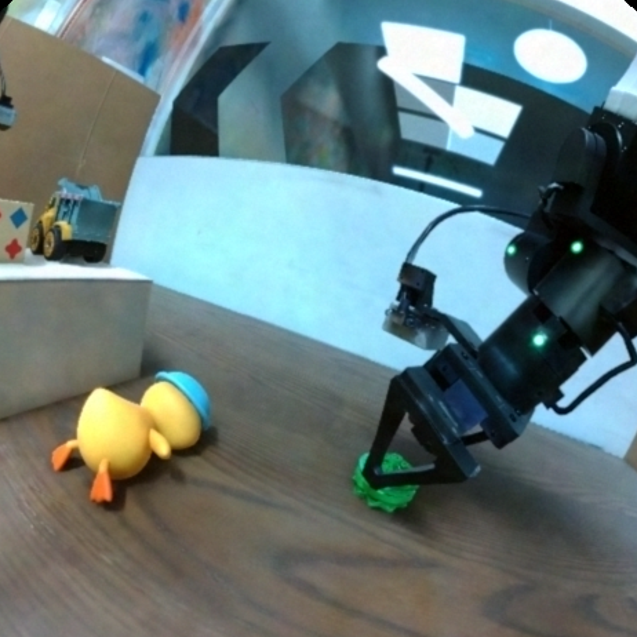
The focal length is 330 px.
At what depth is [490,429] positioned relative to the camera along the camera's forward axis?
143 millimetres

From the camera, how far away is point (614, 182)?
4.05 inches

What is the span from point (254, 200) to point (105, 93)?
0.587 metres

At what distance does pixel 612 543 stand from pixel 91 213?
61.6 cm

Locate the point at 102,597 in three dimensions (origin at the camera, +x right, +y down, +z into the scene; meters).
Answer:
(-0.094, 0.114, 0.078)

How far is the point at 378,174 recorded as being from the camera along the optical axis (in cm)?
70.8

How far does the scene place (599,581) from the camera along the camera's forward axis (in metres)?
0.132

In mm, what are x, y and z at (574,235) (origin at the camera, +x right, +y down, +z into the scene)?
(175, -64, 172)

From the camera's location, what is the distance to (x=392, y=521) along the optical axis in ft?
0.635

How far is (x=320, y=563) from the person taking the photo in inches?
5.62

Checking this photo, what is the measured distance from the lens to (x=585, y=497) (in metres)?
0.284

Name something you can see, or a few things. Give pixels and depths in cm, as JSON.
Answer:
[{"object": "yellow duck toy", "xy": [119, 429], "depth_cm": 14.7}, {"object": "white box", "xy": [93, 323], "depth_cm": 22.1}]

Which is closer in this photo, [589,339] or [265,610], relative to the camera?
[265,610]

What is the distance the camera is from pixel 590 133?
112mm

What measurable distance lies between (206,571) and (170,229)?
87.3cm

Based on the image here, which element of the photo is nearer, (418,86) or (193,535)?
(193,535)

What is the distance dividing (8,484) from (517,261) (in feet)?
1.203
